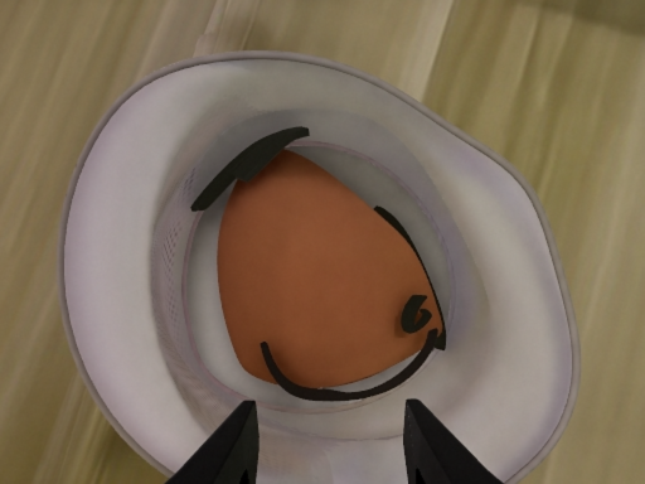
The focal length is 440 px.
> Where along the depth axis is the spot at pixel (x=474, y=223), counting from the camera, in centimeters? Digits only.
18.9
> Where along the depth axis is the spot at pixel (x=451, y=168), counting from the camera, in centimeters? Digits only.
18.3
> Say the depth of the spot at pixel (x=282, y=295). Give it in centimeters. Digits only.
24.4
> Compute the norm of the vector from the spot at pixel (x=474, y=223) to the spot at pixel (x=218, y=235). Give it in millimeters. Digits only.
158
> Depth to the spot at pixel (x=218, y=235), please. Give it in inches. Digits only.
10.9
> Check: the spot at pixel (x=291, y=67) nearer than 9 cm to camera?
No.
